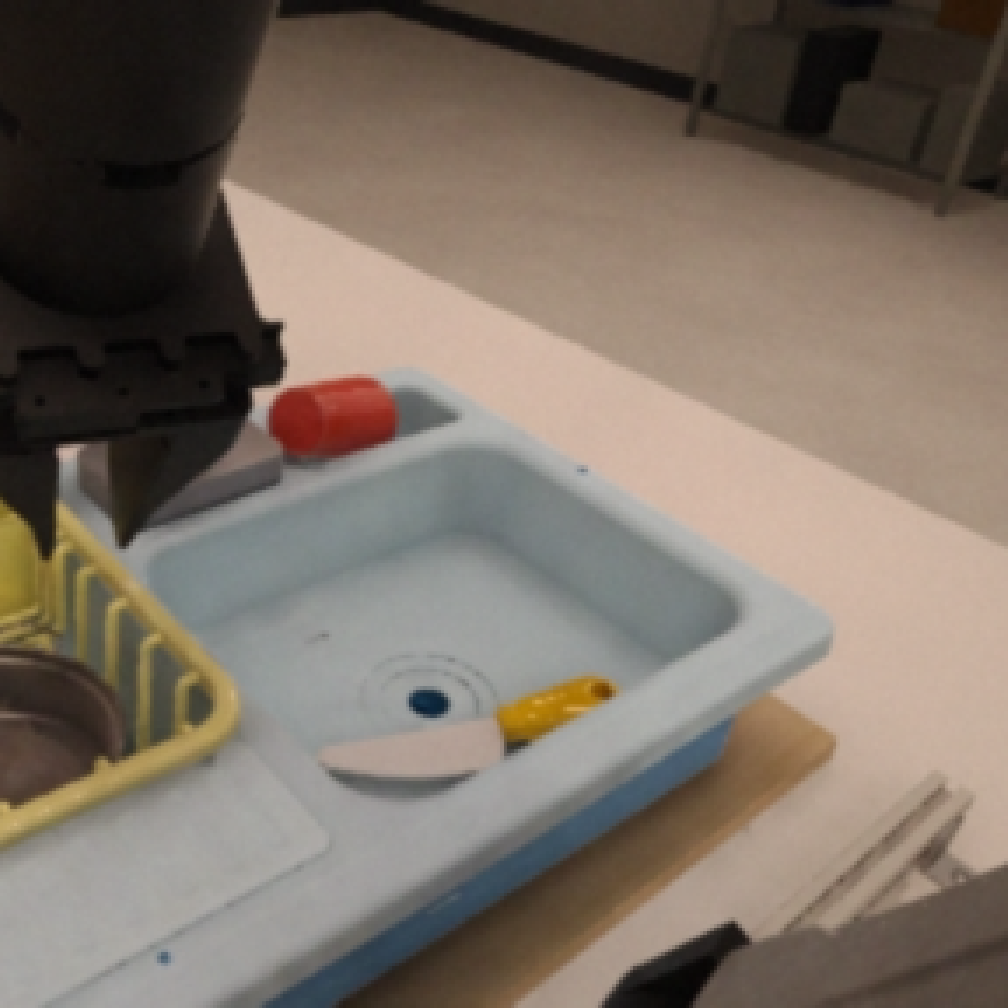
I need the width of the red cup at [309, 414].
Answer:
Roughly 3.6 cm.
